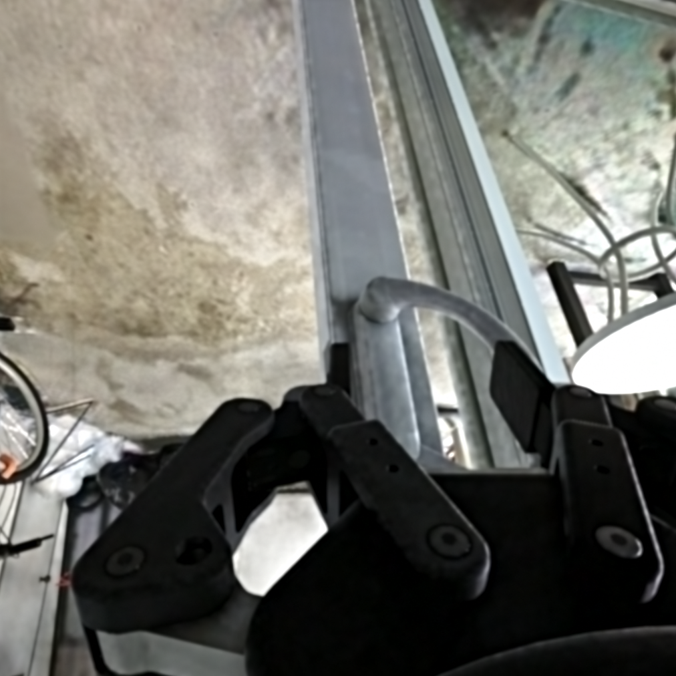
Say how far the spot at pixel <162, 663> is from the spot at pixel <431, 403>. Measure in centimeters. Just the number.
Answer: 20.7
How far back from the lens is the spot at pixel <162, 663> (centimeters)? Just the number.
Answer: 7.2
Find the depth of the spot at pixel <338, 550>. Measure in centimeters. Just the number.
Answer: 7.6
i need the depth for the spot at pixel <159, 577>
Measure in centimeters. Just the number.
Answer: 7.0
